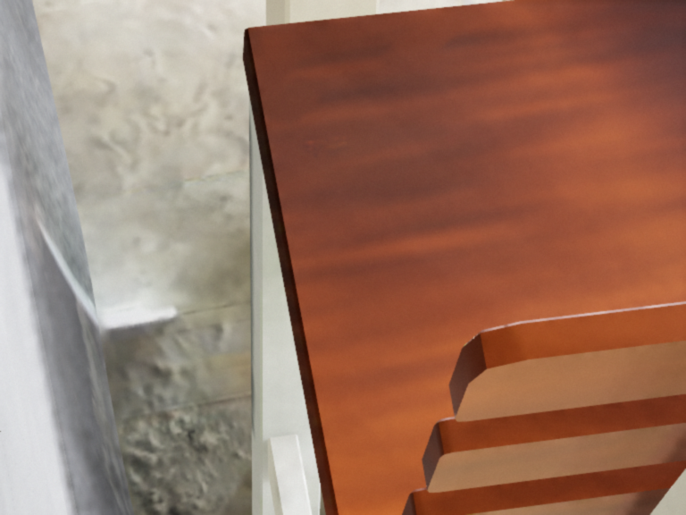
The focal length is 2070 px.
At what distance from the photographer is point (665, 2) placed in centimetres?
115.1

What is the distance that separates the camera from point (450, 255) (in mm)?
1039

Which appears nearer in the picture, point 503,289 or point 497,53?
point 503,289

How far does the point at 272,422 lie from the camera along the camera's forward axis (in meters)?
1.35

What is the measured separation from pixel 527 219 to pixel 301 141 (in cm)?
12.6

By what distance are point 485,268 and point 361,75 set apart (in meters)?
0.14

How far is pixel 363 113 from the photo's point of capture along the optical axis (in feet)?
3.60

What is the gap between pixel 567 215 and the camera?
105.6 centimetres

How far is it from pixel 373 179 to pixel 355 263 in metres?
0.06

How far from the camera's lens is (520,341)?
53.5 centimetres

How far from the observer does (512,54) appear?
1.12 metres

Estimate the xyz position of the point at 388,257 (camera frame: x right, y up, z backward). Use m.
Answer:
(0.023, 0.000, -1.037)

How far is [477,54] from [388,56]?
4.9 centimetres

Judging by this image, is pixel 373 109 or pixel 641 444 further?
pixel 373 109

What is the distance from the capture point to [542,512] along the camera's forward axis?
2.253ft

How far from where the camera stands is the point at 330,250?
103.9cm

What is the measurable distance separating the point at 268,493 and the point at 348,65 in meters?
0.41

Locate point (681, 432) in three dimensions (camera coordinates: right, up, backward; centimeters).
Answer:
(10.2, -5.2, -62.0)

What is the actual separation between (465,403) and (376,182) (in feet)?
1.68

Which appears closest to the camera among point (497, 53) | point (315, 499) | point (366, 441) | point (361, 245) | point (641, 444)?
point (641, 444)

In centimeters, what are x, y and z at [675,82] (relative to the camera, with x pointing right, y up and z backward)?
(17.9, 9.4, -111.4)

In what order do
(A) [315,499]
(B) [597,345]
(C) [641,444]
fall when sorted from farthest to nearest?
(A) [315,499] → (C) [641,444] → (B) [597,345]

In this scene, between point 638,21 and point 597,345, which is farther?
point 638,21
